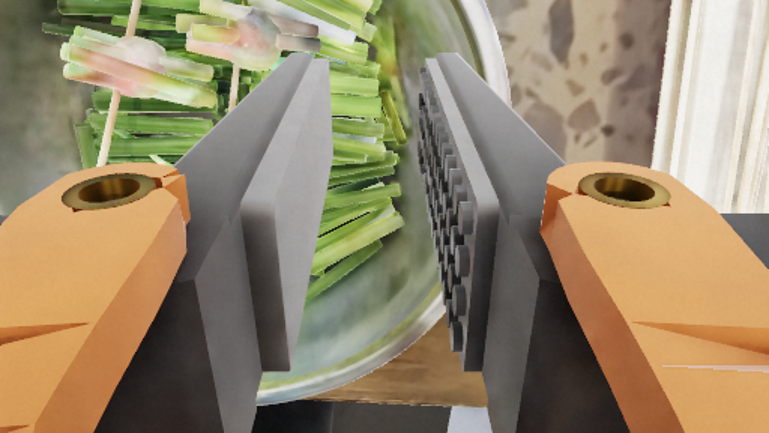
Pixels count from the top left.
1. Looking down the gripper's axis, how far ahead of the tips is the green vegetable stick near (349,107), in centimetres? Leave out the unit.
12.4
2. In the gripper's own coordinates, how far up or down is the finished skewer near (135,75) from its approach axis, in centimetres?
down: 1.7
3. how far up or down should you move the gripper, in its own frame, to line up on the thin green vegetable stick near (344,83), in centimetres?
down: 2.6
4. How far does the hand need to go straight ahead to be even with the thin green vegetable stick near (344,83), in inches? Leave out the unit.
4.9
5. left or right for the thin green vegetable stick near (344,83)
left
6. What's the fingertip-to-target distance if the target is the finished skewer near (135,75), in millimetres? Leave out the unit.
138
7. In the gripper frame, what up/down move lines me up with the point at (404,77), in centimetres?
down: 2.7
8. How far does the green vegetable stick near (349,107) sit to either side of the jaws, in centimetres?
left: 1.2
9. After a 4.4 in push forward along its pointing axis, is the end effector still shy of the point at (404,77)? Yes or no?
yes
